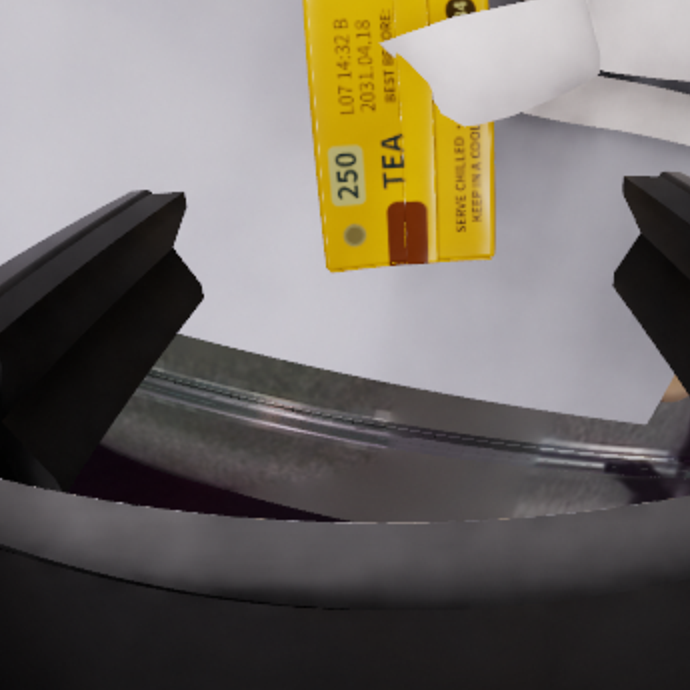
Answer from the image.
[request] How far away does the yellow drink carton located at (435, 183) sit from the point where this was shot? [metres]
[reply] The camera is 0.110 metres from the yellow drink carton located at (435, 183).
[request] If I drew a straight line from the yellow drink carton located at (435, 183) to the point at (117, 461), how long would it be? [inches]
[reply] They're about 52.9 inches apart.
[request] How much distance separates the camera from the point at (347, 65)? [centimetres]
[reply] I'd say 10.0 centimetres.
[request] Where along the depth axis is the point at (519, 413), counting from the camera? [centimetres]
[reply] Estimated at 106.7 centimetres.
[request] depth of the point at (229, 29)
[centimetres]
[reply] It's about 19.0 centimetres away.
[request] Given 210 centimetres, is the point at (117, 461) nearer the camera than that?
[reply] Yep.
